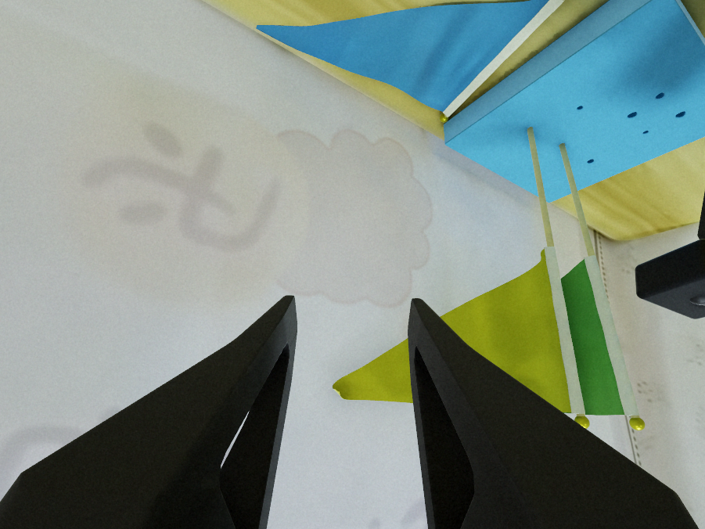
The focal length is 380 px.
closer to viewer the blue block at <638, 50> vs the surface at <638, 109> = the blue block at <638, 50>
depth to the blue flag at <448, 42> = 319 millimetres
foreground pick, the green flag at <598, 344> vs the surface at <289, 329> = the surface at <289, 329>
